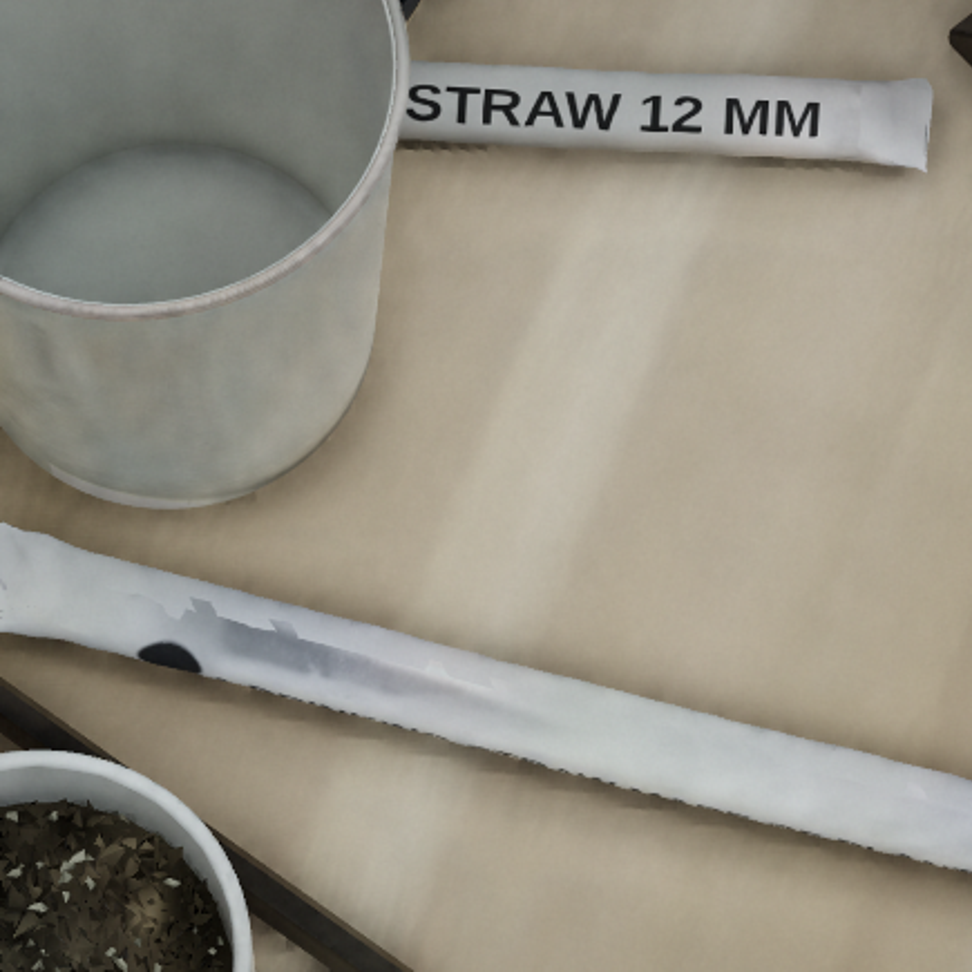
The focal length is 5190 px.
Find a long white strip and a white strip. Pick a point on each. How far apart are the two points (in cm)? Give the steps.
Long white strip: at (479, 713), depth ≈ 100.2 cm
White strip: at (539, 101), depth ≈ 105.9 cm
Offset in the image plane ≈ 12.2 cm
Depth offset = 105.9 - 100.2 = 5.7 cm
Straight-line distance = √(offset in the image plane² + depth offset²) = √(12.2² + 5.7²) = 13.5 cm
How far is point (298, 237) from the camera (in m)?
1.056
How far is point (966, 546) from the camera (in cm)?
103.8
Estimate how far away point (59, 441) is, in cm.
100.6
